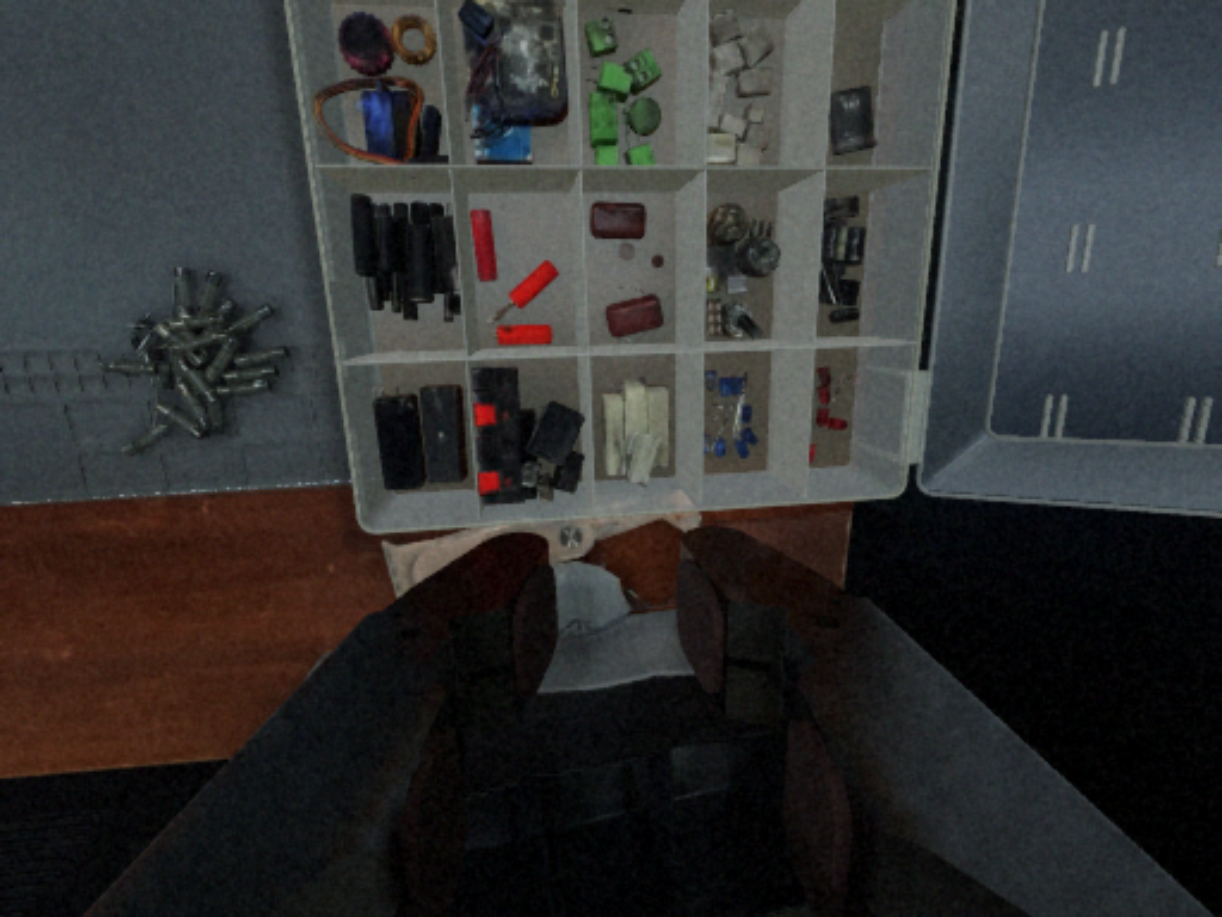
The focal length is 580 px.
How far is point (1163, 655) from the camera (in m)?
0.58
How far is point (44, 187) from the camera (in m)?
0.22
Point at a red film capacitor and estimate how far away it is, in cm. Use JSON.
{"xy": [650, 306], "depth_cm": 24.9}
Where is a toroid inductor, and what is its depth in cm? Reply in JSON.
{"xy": [409, 20], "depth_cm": 21.3}
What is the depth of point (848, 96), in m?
0.24
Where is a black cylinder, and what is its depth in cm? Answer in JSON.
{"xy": [392, 225], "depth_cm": 22.4}
